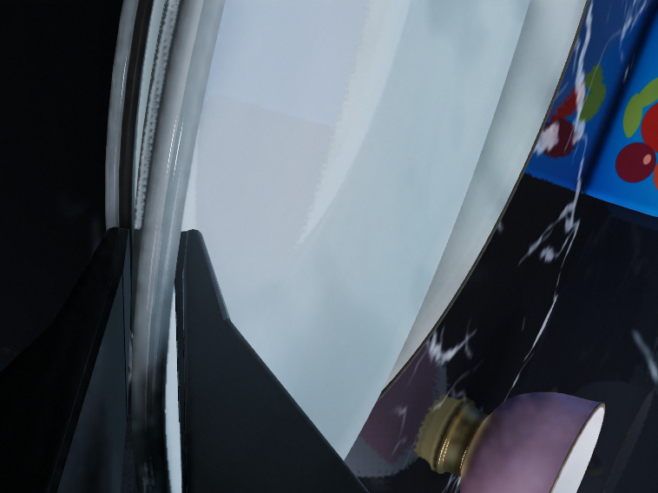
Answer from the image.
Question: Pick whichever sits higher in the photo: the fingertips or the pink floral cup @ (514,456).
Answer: The fingertips.

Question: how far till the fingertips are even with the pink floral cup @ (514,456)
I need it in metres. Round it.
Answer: Approximately 0.25m.

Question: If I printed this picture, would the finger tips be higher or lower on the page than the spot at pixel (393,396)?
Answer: Higher.

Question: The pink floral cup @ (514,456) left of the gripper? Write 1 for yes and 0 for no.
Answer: 0

